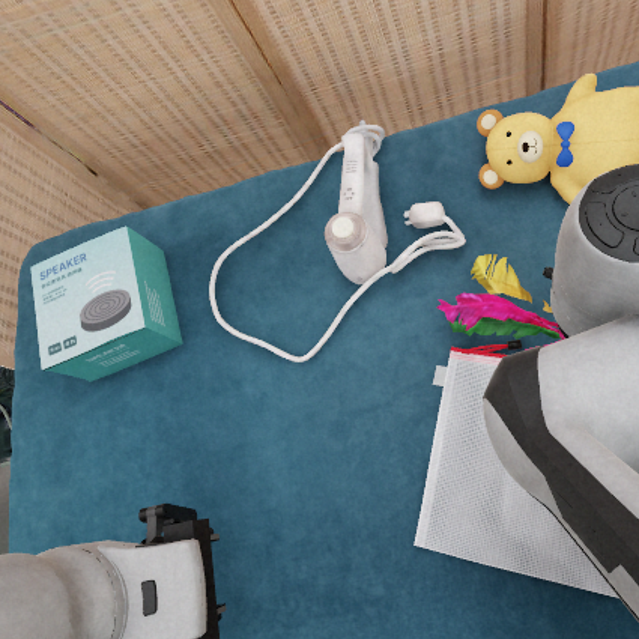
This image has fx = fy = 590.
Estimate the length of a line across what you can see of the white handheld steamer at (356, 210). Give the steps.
Real span ≈ 22.1 cm
Endpoints: (356, 126), (356, 283)
Span in the image = 283 - 126 = 157 px
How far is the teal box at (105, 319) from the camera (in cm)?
85.6
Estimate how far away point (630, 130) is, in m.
0.70
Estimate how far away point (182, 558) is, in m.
0.41
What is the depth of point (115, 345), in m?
0.81
